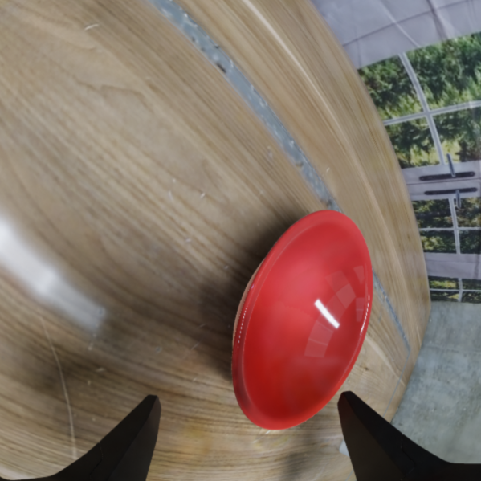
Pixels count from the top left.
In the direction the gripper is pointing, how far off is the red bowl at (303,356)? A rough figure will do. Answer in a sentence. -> The approach-axis offset between the TCP and the red bowl is 10cm.
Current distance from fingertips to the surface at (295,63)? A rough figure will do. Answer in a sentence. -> Distance from the claw tips to the surface at (295,63) is estimated at 30cm.
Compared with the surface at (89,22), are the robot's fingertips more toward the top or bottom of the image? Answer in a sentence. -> The robot's fingertips are nearer the bottom of the image than the surface at (89,22).
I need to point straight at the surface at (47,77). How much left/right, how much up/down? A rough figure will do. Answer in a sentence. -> To aim the arm at the surface at (47,77), jog it 11cm to the left and 15cm up.
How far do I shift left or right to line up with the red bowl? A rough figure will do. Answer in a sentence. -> Lining my fingers up with the red bowl takes a sideways move of 5cm to the right.
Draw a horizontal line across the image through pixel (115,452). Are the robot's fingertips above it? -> Yes.
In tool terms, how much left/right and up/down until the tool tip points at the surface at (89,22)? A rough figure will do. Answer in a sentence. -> Centering the claw on the surface at (89,22) means moving it 10cm to the left and 20cm up.
